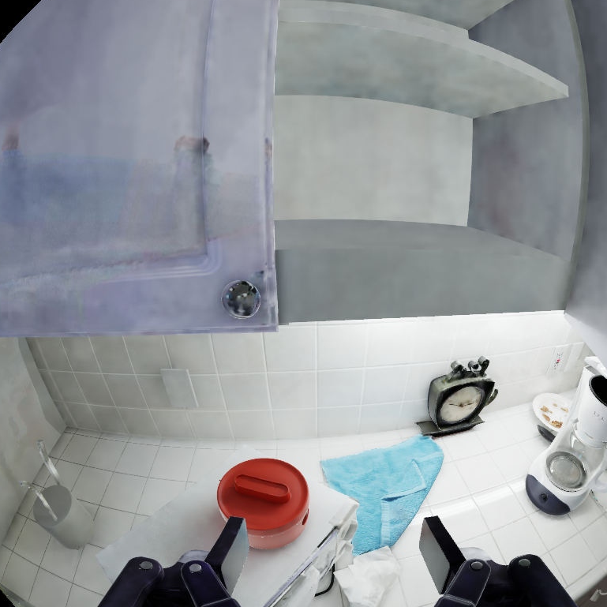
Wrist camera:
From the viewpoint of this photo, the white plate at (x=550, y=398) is 71cm away.
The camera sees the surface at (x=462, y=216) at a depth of 51cm.
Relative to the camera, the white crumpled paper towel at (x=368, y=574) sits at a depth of 36cm.
